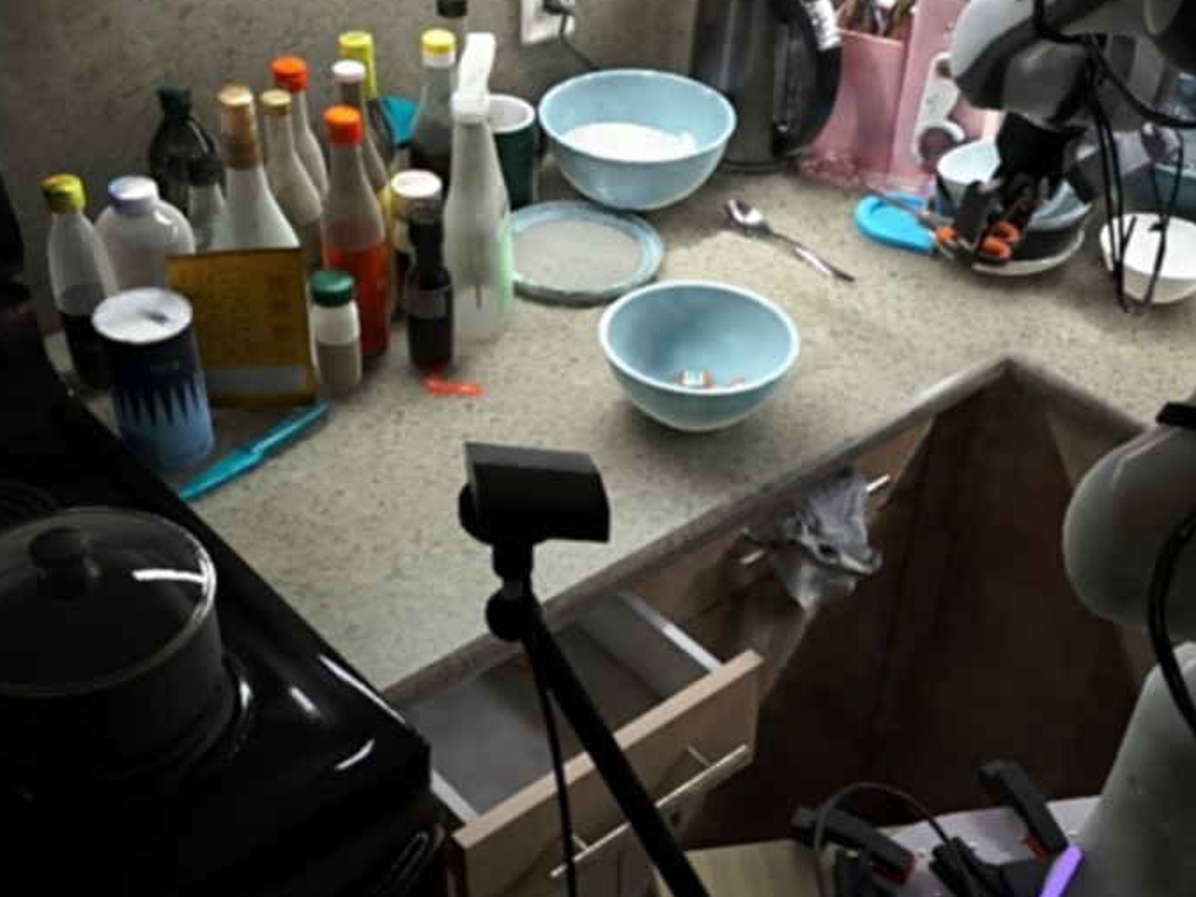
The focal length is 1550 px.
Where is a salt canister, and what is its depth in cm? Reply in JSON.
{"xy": [154, 326], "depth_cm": 130.5}
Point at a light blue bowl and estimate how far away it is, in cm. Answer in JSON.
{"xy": [719, 333], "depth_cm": 151.2}
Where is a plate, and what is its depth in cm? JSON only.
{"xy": [616, 255], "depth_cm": 167.6}
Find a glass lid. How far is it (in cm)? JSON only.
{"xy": [135, 568], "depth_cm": 106.1}
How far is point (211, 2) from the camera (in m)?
1.451
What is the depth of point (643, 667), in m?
1.389
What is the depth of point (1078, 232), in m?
1.648
